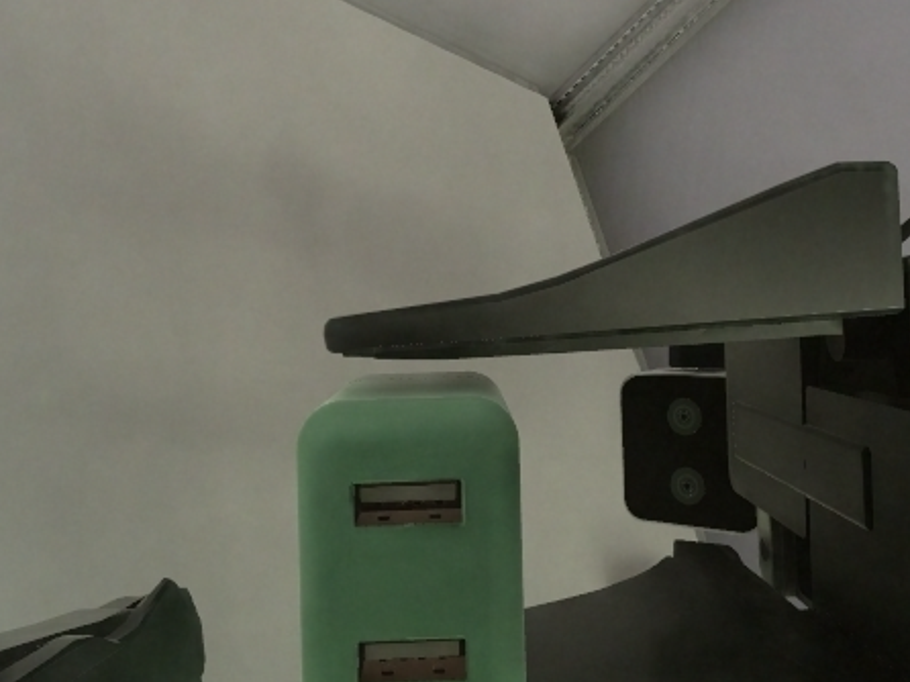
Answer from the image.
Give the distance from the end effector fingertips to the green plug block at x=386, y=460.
3.2 cm

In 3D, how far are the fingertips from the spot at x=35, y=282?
30.2 cm

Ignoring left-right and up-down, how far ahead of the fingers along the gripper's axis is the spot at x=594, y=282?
5.0 cm

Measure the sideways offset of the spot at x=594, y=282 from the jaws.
right 0.5 cm

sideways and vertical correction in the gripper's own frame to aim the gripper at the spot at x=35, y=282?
left 16.9 cm / down 10.5 cm

